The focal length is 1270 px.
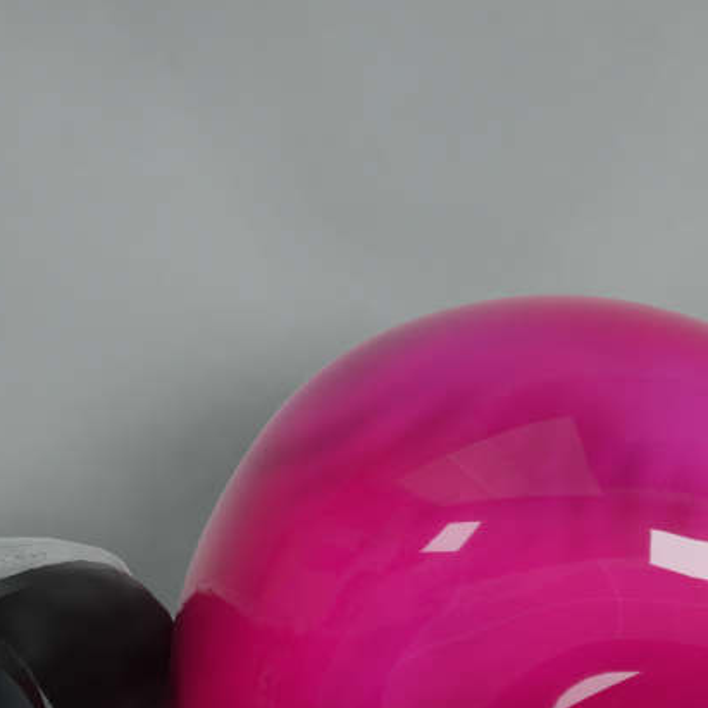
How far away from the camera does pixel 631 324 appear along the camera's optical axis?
112 millimetres

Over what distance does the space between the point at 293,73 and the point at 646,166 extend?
6.2cm

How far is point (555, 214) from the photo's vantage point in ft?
0.71

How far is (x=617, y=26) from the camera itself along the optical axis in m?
0.21

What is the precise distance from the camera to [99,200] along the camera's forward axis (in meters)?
0.20

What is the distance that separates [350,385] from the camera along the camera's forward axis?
11.6cm

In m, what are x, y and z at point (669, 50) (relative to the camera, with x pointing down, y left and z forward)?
(-0.051, -0.053, 0.214)

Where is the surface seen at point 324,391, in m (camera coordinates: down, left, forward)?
(0.004, 0.003, 0.119)

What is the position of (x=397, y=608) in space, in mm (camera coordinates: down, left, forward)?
(20, -3, 101)

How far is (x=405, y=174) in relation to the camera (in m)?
0.21

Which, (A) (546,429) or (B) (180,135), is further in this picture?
(B) (180,135)

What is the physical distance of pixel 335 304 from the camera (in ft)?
0.70

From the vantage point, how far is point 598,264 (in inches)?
8.56

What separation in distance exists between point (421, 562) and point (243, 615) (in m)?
0.02

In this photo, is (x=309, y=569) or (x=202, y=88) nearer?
(x=309, y=569)

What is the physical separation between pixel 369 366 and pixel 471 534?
23 mm

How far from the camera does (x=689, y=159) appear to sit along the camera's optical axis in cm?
21.7

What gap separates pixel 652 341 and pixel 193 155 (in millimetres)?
113

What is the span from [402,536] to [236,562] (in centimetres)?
1.9

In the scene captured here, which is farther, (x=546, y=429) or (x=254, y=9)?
(x=254, y=9)
